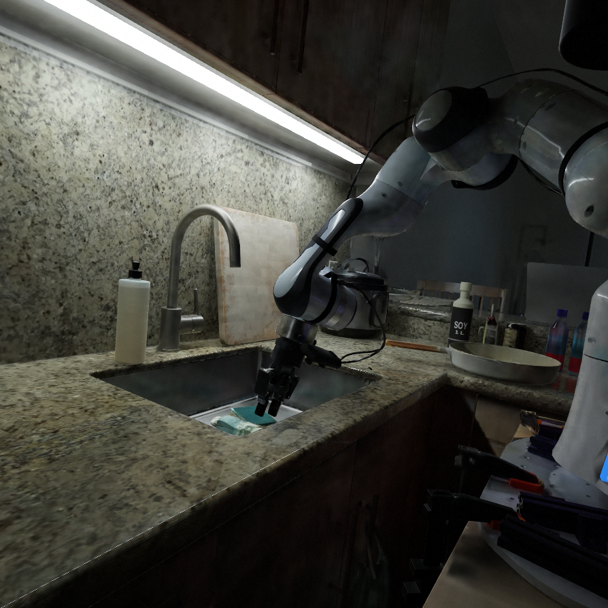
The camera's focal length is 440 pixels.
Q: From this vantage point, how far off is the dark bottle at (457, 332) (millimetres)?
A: 1492
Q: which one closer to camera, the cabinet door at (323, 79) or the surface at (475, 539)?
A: surface at (475, 539)
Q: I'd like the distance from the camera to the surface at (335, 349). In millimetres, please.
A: 1315
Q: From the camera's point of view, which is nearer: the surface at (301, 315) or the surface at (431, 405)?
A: surface at (301, 315)
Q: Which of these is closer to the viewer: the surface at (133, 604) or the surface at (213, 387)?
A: surface at (133, 604)
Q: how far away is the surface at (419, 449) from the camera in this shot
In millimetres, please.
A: 1158
